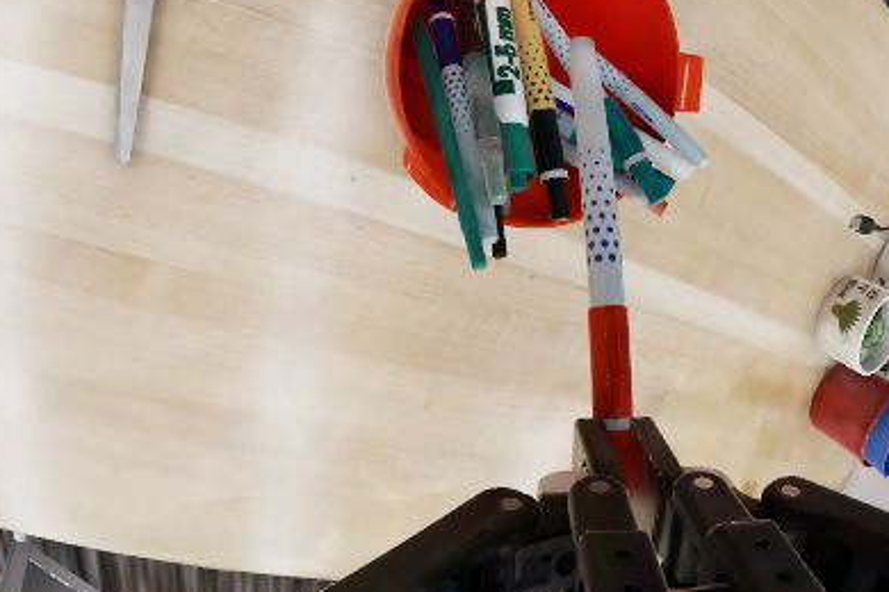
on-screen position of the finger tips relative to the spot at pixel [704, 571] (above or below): Above
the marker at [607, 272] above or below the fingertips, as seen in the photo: Above
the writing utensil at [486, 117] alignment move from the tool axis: Left 3.6 centimetres; up 9.5 centimetres
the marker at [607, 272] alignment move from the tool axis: Left 0.2 centimetres; up 4.7 centimetres
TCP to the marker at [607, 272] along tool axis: 1.2 centimetres
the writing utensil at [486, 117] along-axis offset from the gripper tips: 10.4 centimetres
